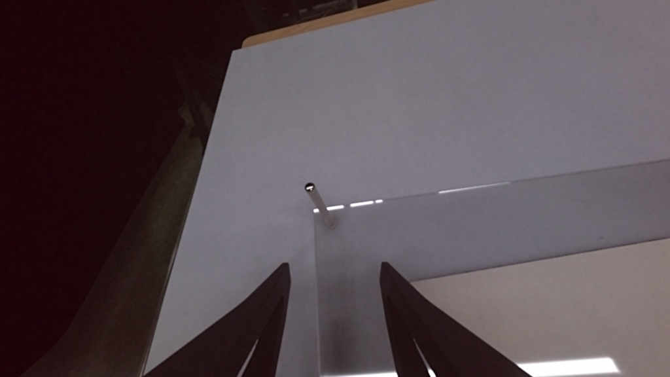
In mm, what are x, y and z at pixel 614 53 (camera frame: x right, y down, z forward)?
(290, -140, 211)

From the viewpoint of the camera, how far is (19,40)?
21.25 inches

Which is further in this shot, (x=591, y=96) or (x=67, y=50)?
(x=67, y=50)

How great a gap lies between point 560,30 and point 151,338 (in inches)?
46.92

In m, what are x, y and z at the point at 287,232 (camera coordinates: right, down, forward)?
(-0.042, 0.038, 0.178)

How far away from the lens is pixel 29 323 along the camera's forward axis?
57.2 centimetres

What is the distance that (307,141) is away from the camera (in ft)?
0.737

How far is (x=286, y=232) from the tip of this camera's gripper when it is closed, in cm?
8.5

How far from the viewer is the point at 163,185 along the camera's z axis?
3.458 ft

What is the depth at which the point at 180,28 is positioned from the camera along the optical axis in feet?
3.211

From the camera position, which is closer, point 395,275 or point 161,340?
point 395,275

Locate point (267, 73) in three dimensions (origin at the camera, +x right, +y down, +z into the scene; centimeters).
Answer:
(-9.9, -17.0, 30.1)

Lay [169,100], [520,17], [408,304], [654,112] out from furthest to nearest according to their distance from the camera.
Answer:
1. [169,100]
2. [520,17]
3. [654,112]
4. [408,304]

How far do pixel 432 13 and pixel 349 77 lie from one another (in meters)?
0.176

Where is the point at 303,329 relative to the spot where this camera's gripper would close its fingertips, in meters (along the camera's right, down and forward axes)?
(-0.022, 0.056, 0.037)

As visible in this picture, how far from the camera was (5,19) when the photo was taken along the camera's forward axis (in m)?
0.522

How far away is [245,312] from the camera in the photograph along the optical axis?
63 mm

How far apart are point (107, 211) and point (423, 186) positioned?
1.081m

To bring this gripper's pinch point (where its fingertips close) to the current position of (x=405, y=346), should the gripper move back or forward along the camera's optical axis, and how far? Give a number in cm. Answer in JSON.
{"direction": "back", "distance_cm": 2.5}

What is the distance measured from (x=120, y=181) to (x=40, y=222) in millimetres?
233

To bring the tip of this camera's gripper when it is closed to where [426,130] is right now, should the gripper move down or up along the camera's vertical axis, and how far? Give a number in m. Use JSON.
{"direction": "up", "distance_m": 0.101}

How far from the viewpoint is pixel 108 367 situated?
2.280 feet

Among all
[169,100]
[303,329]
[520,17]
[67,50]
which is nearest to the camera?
[303,329]

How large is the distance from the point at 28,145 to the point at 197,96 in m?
0.978

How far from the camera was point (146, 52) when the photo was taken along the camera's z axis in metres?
0.952

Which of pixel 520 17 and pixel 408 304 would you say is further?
pixel 520 17

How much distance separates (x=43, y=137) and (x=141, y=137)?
0.879 ft
